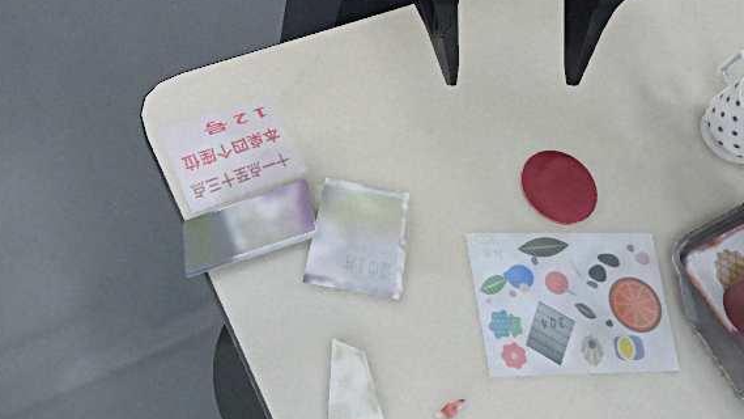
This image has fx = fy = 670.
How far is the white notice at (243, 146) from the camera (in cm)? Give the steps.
Physical size ≈ 12.7 cm
Opposite edges: (175, 172), (286, 130)
Size in pixels = √((286 - 175)² + (172 - 130)²) = 119 px
Depth = focal length × physical size / size in pixels = 670 × 12.7 / 119 = 71.5 cm
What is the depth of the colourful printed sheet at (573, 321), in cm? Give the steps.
Physical size ≈ 14.6 cm
Opposite edges: (570, 233), (575, 374)
Size in pixels = √((575 - 570)² + (374 - 233)²) = 141 px
Depth = focal length × physical size / size in pixels = 670 × 14.6 / 141 = 69.4 cm
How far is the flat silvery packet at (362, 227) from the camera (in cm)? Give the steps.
Physical size ≈ 11.5 cm
Opposite edges: (351, 291), (370, 186)
Size in pixels = √((370 - 351)² + (291 - 186)²) = 107 px
Depth = focal length × physical size / size in pixels = 670 × 11.5 / 107 = 72.0 cm
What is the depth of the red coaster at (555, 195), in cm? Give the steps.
Physical size ≈ 8.9 cm
Opposite edges: (529, 158), (588, 217)
Size in pixels = √((588 - 529)² + (217 - 158)²) = 83 px
Depth = focal length × physical size / size in pixels = 670 × 8.9 / 83 = 71.8 cm
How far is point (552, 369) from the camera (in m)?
0.649
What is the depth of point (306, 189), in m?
0.684
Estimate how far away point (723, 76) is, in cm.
81.3
